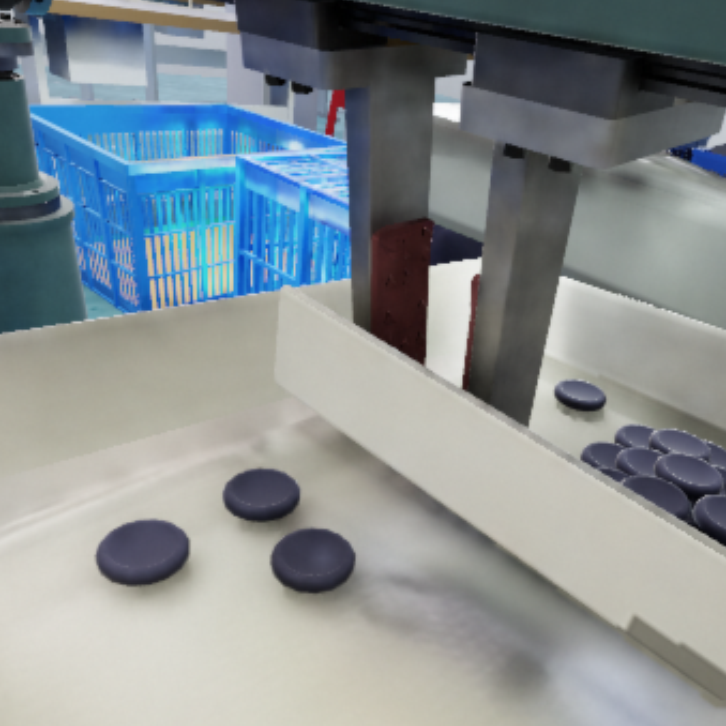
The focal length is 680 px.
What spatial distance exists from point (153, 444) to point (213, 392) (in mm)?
17

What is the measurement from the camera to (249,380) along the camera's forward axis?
16.1 cm

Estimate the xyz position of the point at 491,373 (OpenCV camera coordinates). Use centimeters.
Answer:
(2.5, 0.3, 12.9)

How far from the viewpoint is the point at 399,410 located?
0.448 feet

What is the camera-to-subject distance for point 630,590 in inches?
4.21

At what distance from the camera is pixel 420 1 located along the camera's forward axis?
3.84 inches

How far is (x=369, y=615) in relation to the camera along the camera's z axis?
4.41 inches

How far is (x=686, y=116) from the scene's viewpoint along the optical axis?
0.097m

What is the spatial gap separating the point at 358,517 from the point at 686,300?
14.7 cm

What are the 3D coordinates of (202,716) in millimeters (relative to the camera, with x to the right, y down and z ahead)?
(-22, 50, 94)

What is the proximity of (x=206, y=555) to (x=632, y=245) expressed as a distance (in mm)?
180

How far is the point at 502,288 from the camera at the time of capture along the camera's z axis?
0.119m

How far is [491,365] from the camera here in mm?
128

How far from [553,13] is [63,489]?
11.7 cm

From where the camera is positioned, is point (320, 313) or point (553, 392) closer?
point (320, 313)

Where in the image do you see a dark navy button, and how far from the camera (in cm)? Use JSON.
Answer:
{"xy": [159, 553], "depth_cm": 11.7}
